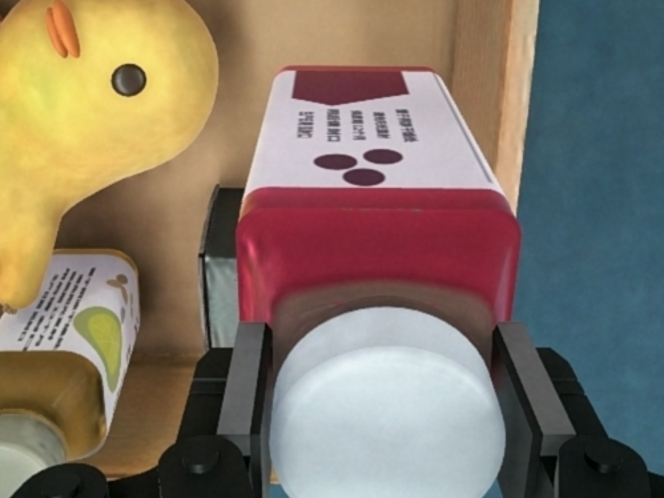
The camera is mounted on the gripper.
Prompt: Looking from the camera, how much further away is the amber drink bottle located at x=27, y=365 than the point at x=192, y=448, in inches?
Response: 9.2 in.

Prompt: Depth estimate for the point at x=165, y=221, please. In inches, please.
Response: 18.0 in.

Prompt: depth of the yellow plush duck located at x=76, y=65
In inches, please.
Response: 12.6 in.

Prompt: depth of the point at x=244, y=434
In inches, please.
Response: 4.7 in.

Prompt: Which is more close to camera, the point at x=88, y=497 or the point at x=201, y=93?
Response: The point at x=88, y=497.

Prompt: The point at x=363, y=141 and the point at x=202, y=268: how much farther off is the second one, in inches?
Response: 6.9 in.

Prompt: Please compute the straight-line distance between the yellow plush duck located at x=76, y=65 and the amber drink bottle located at x=27, y=365. In inches, please.
Response: 5.2 in.

Prompt: Next, the distance between the point at x=202, y=268 and the point at x=88, y=497. In inches, please.
Response: 10.6 in.

